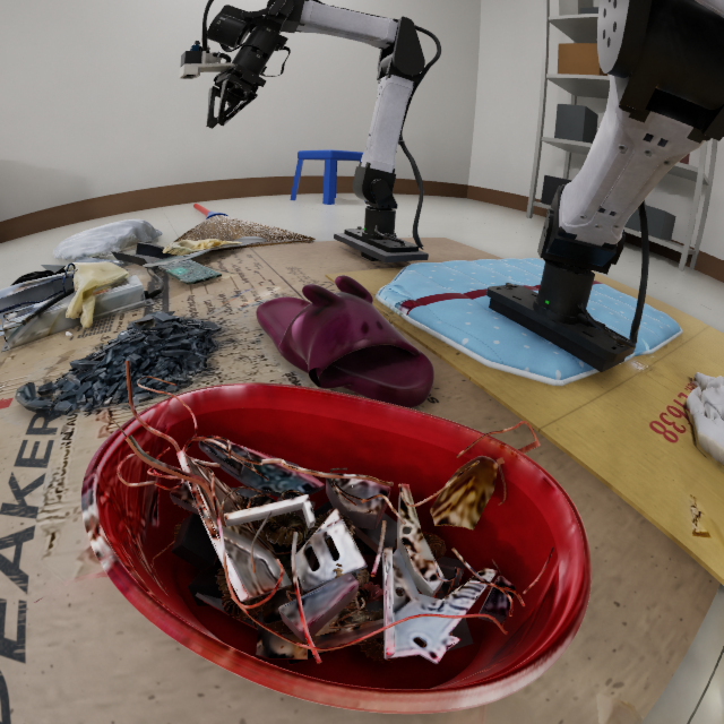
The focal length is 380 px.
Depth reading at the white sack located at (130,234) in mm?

About 831 millimetres

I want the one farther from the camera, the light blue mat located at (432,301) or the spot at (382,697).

The light blue mat located at (432,301)

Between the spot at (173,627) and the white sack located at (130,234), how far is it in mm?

About 1026 millimetres

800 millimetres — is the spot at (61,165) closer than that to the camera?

No

